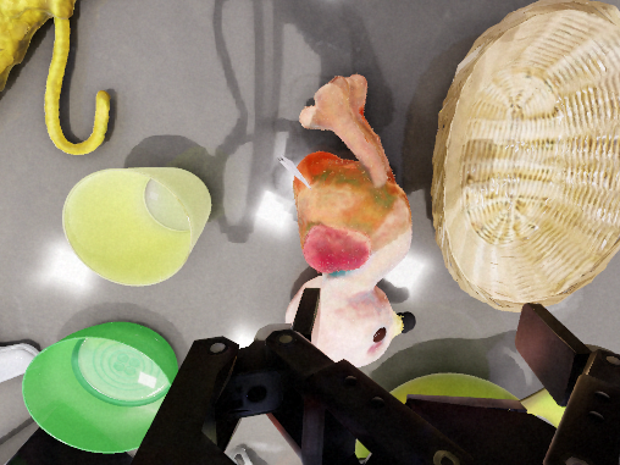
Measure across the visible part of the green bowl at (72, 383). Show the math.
Physical size ≈ 12.1 cm
Edges: (65, 444), (126, 322)
Size in pixels = √((126 − 65)² + (444 − 322)²) = 136 px
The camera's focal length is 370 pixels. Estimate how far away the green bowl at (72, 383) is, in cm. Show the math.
Distance from the camera = focal length × physical size / size in pixels = 370 × 12.1 / 136 = 32.9 cm
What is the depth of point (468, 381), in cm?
33.1
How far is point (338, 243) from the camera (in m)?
0.26
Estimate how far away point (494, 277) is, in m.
0.32
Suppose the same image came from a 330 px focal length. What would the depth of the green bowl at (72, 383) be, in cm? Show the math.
Distance from the camera = focal length × physical size / size in pixels = 330 × 12.1 / 136 = 29.4 cm
